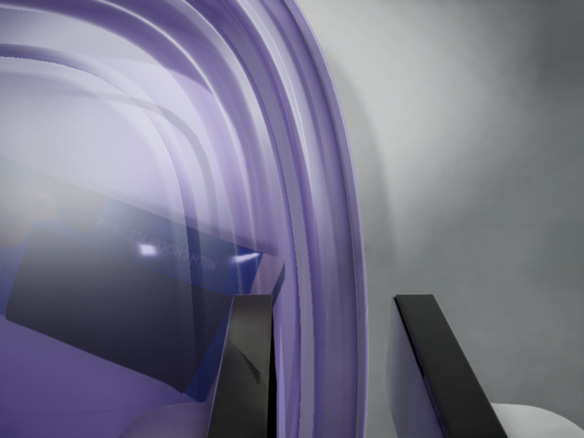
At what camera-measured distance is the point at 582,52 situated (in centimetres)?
16.1

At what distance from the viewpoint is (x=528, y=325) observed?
0.170m

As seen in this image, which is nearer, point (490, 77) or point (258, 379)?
point (258, 379)

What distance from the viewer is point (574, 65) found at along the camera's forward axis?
0.528 feet

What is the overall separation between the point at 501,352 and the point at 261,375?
12.7cm

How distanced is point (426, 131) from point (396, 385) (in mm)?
97

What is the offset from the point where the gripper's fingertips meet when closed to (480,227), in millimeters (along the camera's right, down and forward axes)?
(53, -20, 70)

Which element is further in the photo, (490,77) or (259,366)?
(490,77)

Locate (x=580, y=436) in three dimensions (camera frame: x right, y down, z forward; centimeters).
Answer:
(3.5, 2.7, 6.2)

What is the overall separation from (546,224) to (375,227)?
5.6 cm

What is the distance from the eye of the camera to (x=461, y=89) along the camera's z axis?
161 mm

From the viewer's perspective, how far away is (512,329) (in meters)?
0.170

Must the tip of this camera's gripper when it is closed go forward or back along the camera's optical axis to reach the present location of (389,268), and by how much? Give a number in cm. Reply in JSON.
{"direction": "forward", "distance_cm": 7.1}

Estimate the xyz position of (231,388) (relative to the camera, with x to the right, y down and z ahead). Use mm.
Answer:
(-8, 22, 67)

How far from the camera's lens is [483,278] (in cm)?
16.8

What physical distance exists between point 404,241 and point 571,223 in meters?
0.055

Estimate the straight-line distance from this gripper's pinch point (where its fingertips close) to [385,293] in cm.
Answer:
7.5

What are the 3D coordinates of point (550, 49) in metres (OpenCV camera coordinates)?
(0.081, -0.053, 0.160)

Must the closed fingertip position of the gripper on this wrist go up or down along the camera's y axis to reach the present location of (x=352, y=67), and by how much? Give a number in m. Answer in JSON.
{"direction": "up", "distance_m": 0.071}

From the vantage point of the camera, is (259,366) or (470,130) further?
(470,130)

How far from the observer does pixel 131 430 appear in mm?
63

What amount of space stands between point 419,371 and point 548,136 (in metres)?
0.122

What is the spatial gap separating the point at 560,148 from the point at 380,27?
69mm

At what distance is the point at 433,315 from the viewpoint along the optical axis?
3.30 inches

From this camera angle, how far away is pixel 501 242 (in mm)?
167
